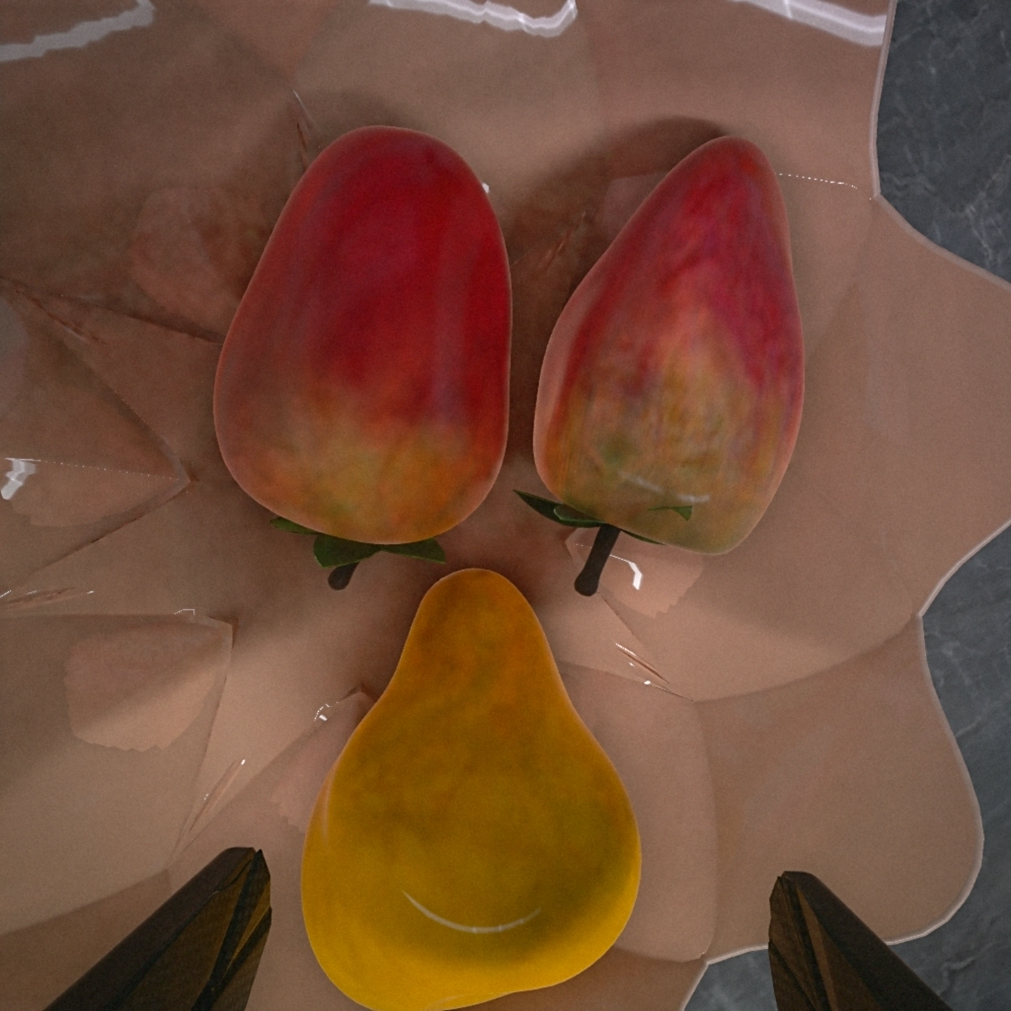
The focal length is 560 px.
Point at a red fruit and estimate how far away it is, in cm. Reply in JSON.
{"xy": [359, 311], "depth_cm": 8.3}
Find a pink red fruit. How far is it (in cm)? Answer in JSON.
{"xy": [694, 273], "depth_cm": 8.6}
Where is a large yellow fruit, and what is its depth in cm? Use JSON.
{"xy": [438, 897], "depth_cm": 8.5}
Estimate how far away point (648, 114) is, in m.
0.112
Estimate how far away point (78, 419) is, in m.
0.115
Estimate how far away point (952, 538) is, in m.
0.116
